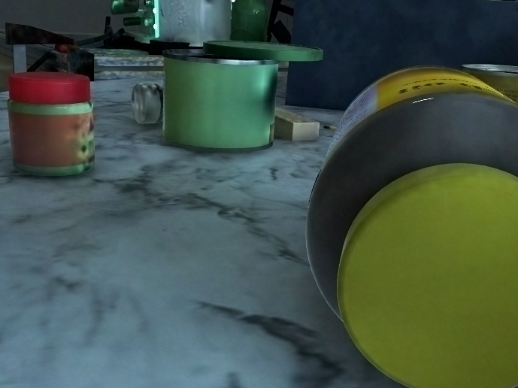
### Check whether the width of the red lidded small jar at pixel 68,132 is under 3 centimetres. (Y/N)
N

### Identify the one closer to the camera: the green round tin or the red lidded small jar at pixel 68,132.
The red lidded small jar

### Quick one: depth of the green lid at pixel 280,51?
43.3 centimetres

